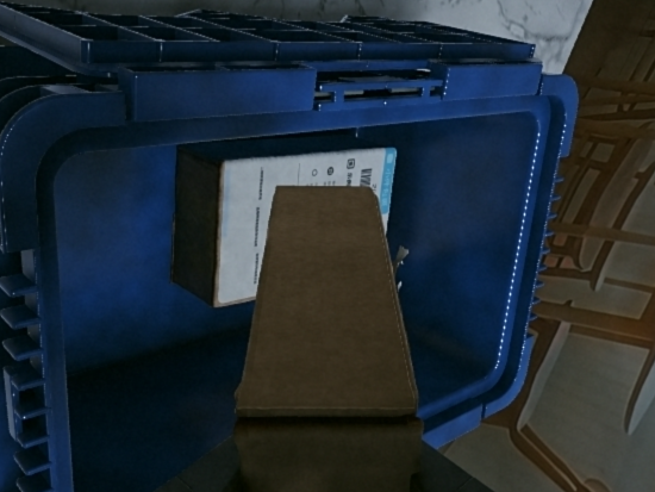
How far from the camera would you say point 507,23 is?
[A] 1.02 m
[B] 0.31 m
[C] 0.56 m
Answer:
C
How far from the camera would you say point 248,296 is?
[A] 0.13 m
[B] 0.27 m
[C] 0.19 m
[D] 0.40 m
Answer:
D
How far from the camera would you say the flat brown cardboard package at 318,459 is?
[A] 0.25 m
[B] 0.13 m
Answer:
B
